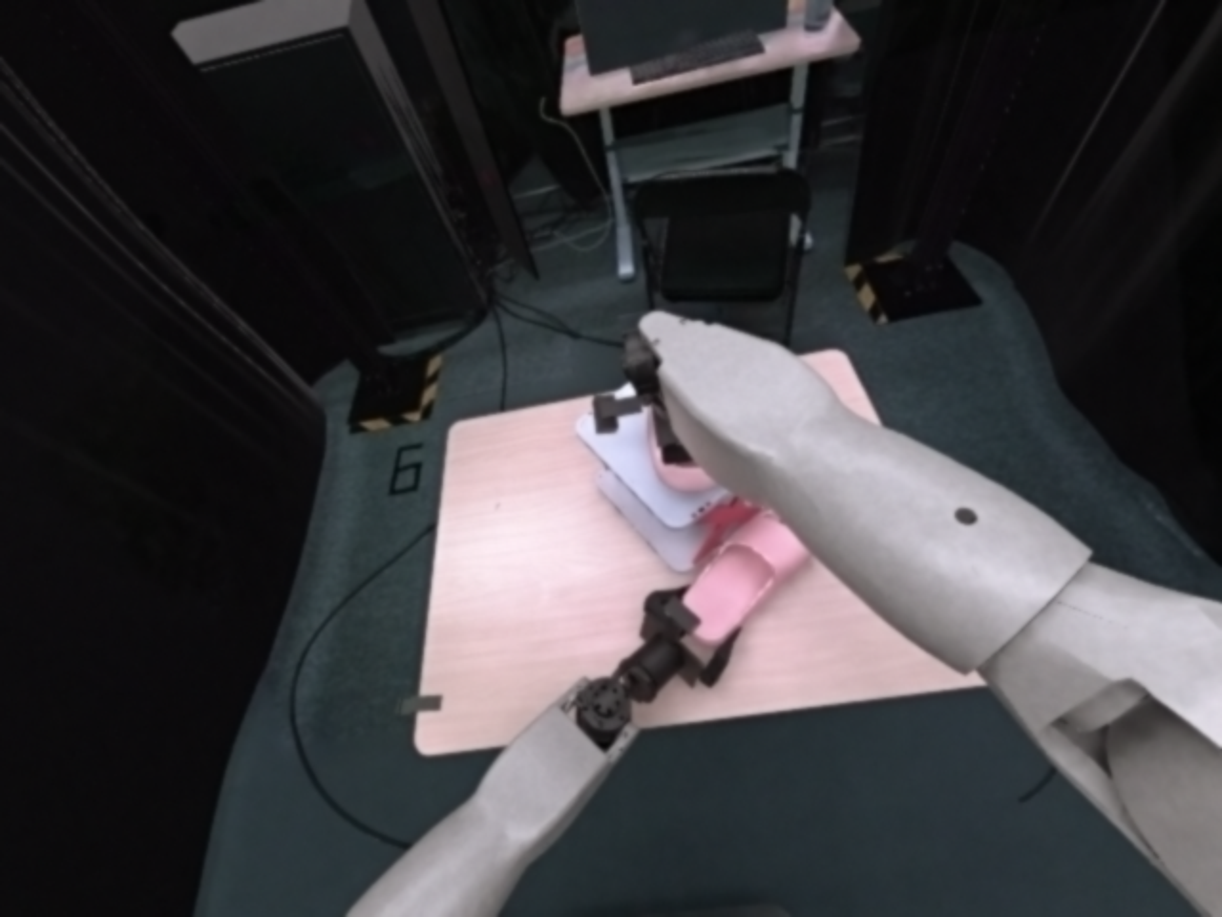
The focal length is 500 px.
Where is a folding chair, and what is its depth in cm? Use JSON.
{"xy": [745, 247], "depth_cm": 141.1}
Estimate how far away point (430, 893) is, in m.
0.440
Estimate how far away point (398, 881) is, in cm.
45.0
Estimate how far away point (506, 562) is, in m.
0.842
